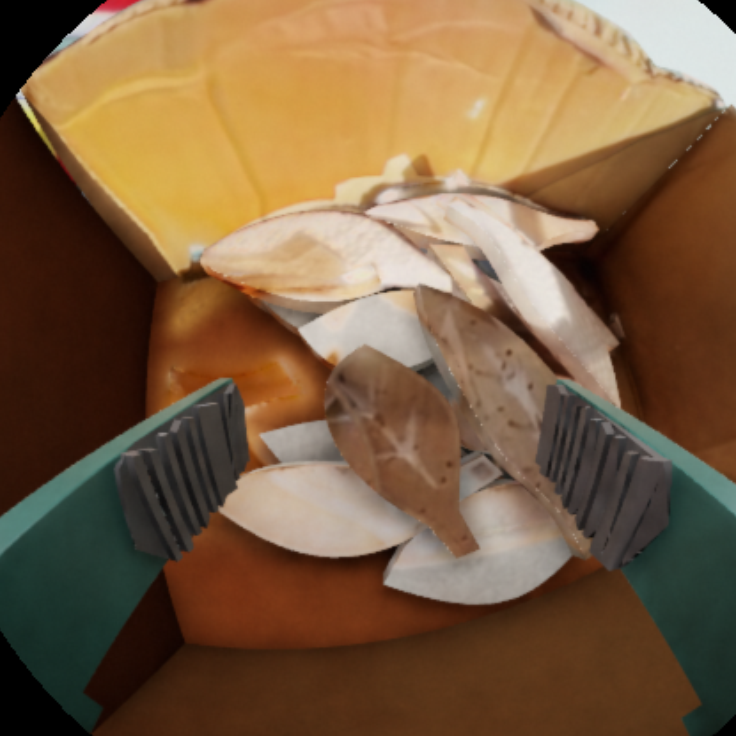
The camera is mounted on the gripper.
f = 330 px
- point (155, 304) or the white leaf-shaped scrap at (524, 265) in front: white leaf-shaped scrap at (524, 265)
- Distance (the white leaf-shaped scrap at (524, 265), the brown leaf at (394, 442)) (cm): 8.8
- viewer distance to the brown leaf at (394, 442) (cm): 10.4
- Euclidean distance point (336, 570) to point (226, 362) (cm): 10.6
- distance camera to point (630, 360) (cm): 14.9
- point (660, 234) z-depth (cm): 11.1
